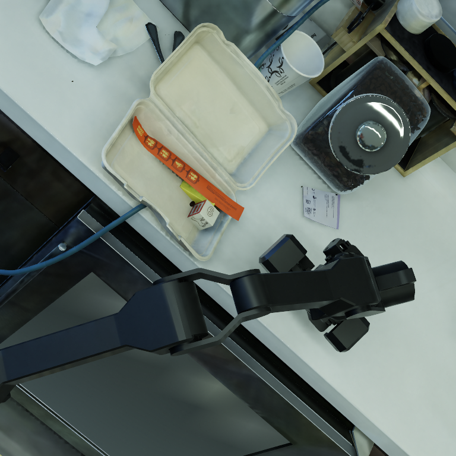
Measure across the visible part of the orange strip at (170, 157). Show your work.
Real span ≈ 21.6 cm
Edge pixels: (132, 125), (240, 216)
Apparent span = √((240 − 132)² + (216 − 125)²) = 141 px
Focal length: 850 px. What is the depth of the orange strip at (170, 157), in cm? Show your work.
Depth = focal length × real span ÷ apparent span = 850 × 21.6 ÷ 141 = 130.2 cm
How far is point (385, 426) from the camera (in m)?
1.351
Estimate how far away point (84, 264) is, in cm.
132.7
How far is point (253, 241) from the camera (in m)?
1.344
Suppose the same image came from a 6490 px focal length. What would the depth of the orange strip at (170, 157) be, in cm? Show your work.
Depth = focal length × real span ÷ apparent span = 6490 × 21.6 ÷ 141 = 994.2 cm
